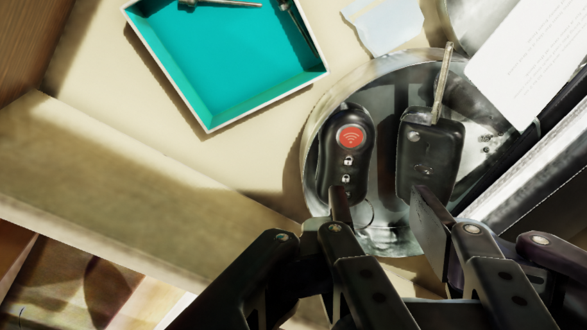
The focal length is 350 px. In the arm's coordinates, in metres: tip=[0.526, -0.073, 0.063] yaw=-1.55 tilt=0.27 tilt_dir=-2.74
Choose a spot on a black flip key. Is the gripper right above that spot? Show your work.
Black flip key: pixel (432, 137)
Going straight down, the gripper lands at: (360, 169)
Error right in the picture ≈ 0.032 m
Error up in the picture ≈ 0.021 m
Picture right, in the arm's axes = (cos(yaw), sin(yaw)) = (cos(-1.55), sin(-1.55)) = (0.021, -1.000)
Picture up, in the arm's axes = (-sin(yaw), cos(yaw)) = (1.000, 0.021)
Move = error right · picture right + error up · picture up = 0.032 · (0.021, -1.000) + 0.021 · (1.000, 0.021) = (0.022, -0.032) m
Goal = tip + move = (0.526, -0.073) + (0.022, -0.032) = (0.548, -0.105) m
Distance to move = √(0.022² + (-0.032)²) = 0.039 m
Lined up (within 0.02 m)? 0.039 ≥ 0.02, so no
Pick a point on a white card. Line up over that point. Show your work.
White card: pixel (584, 7)
Going straight down, the gripper lands at: (360, 169)
Error right in the picture ≈ 0.104 m
Error up in the picture ≈ 0.079 m
Picture right, in the arm's axes = (cos(yaw), sin(yaw)) = (cos(-1.55), sin(-1.55)) = (0.021, -1.000)
Picture up, in the arm's axes = (-sin(yaw), cos(yaw)) = (1.000, 0.021)
Move = error right · picture right + error up · picture up = 0.104 · (0.021, -1.000) + 0.079 · (1.000, 0.021) = (0.081, -0.102) m
Goal = tip + move = (0.526, -0.073) + (0.081, -0.102) = (0.607, -0.175) m
Distance to move = √(0.081² + (-0.102)²) = 0.130 m
Lined up before the move (within 0.02 m)? 0.130 ≥ 0.02, so no
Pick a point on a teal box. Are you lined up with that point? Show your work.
Teal box: pixel (260, 58)
Going straight down, the gripper lands at: (360, 169)
Error right in the picture ≈ -0.052 m
Error up in the picture ≈ 0.057 m
Picture right, in the arm's axes = (cos(yaw), sin(yaw)) = (cos(-1.55), sin(-1.55)) = (0.021, -1.000)
Picture up, in the arm's axes = (-sin(yaw), cos(yaw)) = (1.000, 0.021)
Move = error right · picture right + error up · picture up = -0.052 · (0.021, -1.000) + 0.057 · (1.000, 0.021) = (0.056, 0.053) m
Goal = tip + move = (0.526, -0.073) + (0.056, 0.053) = (0.582, -0.020) m
Distance to move = √(0.056² + 0.053²) = 0.077 m
Lined up (within 0.02 m)? 0.077 ≥ 0.02, so no
